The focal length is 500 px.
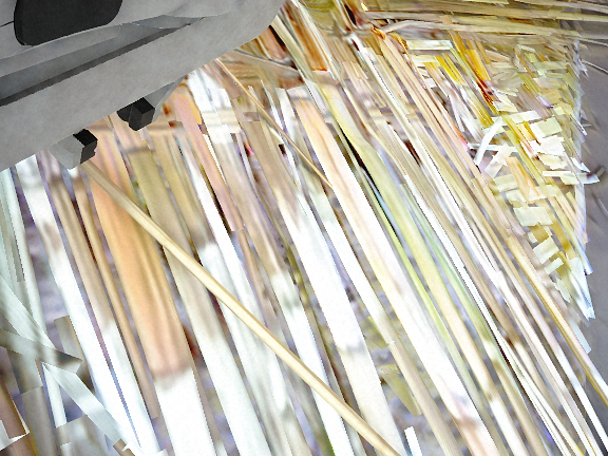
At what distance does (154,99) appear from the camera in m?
0.273

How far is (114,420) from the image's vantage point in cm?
24.2

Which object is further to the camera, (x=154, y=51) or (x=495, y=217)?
(x=495, y=217)

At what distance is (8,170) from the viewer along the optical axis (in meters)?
0.290

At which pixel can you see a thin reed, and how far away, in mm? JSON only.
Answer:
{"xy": [226, 78], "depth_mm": 398}

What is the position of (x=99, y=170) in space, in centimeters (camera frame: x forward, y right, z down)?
(30.4, -12.2, -3.4)

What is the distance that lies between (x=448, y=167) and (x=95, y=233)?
0.313 m

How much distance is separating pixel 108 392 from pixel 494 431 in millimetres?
250

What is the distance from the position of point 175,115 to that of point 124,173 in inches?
2.83

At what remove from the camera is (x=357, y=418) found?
0.294m

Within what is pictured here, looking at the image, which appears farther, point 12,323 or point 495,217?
point 495,217

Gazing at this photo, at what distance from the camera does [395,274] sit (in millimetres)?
368

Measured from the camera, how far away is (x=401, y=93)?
499 millimetres

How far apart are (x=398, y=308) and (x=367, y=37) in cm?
30.5

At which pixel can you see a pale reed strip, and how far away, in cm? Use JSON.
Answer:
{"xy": [124, 201], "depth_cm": 30.1}

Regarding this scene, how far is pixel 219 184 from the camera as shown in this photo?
0.342 metres

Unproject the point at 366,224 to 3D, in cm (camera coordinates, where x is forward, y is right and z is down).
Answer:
(38.1, 4.8, -0.3)

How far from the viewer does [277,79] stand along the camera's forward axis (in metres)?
0.424

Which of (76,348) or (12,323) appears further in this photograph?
(76,348)
